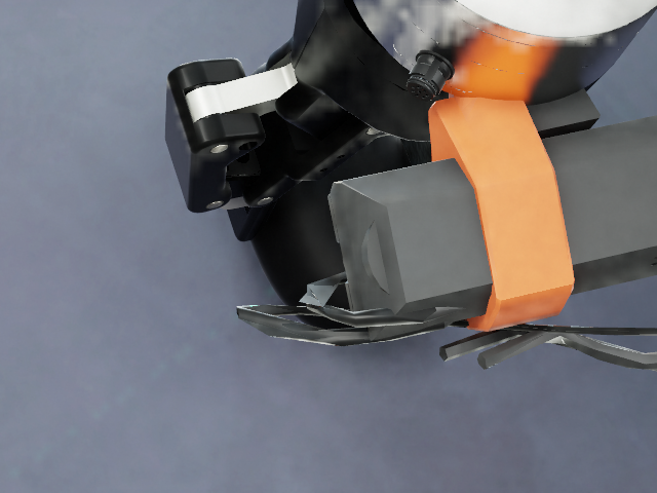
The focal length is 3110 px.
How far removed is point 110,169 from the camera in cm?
104.9

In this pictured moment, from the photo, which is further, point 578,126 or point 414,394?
point 414,394

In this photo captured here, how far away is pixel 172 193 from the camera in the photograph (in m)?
1.05

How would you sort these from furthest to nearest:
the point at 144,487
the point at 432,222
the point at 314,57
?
the point at 144,487 > the point at 314,57 > the point at 432,222

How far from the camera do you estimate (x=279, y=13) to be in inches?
42.85

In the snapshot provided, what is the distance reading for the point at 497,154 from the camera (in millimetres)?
839

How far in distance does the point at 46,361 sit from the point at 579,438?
183 mm

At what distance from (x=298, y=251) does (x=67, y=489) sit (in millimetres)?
107

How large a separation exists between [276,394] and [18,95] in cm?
13.5

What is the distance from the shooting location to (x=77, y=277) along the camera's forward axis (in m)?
1.03

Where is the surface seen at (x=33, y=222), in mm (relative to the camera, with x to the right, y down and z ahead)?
(-98, -8, 1035)

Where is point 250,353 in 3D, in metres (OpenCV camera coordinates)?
(-0.026, 0.036, 1.036)

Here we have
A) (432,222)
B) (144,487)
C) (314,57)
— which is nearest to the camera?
(432,222)

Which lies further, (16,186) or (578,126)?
(16,186)

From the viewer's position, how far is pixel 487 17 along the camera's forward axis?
80.9 cm

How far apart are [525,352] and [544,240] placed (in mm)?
225

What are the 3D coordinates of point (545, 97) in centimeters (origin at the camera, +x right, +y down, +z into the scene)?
(6.0, -4.1, 85.2)

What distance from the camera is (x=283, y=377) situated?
1035 mm

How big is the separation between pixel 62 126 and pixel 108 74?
26 mm

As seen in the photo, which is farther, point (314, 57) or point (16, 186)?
point (16, 186)

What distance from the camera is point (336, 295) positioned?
99.9 cm

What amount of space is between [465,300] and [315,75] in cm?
10.1

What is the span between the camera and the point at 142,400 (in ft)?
3.35
